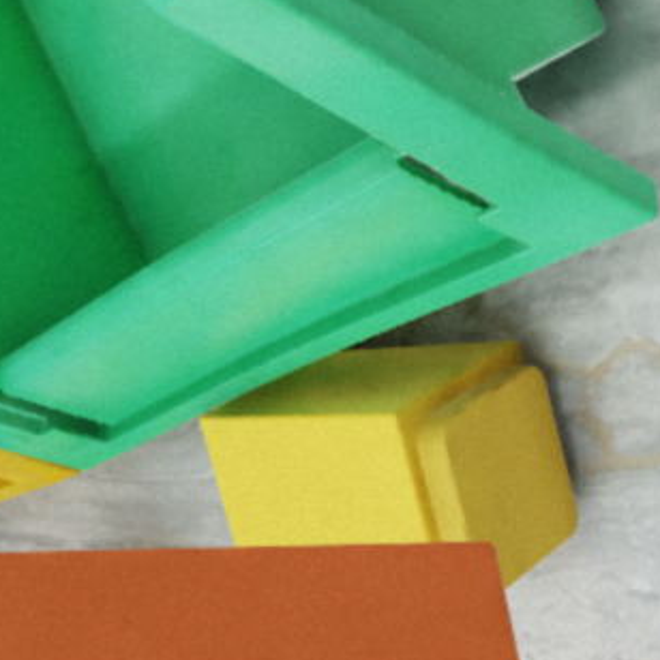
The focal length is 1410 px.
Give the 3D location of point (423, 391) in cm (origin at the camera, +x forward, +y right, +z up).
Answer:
(20.0, 1.3, -0.8)

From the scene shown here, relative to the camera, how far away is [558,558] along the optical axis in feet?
0.740

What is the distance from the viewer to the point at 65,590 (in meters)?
0.070

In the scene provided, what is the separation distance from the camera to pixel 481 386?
20.5 cm

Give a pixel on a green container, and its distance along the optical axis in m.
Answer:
(106, 61), 0.247 m

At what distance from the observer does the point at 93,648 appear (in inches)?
2.68

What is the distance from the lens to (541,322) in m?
0.213

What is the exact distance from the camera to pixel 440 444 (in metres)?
0.193

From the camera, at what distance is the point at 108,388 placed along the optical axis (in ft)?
0.719

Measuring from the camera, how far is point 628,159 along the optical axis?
0.196 m
